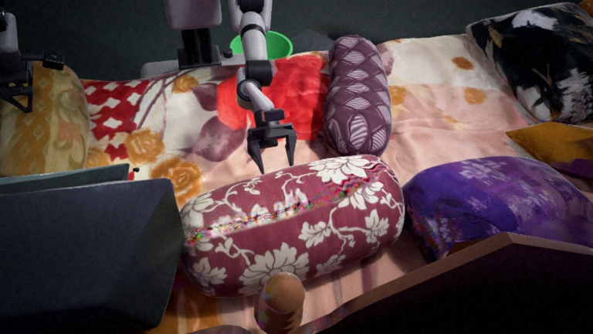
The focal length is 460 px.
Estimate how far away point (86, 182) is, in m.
0.818
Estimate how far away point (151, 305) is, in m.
0.844
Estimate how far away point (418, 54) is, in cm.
152.8
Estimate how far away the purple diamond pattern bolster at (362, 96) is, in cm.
127.9
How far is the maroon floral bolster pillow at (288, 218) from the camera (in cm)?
92.4
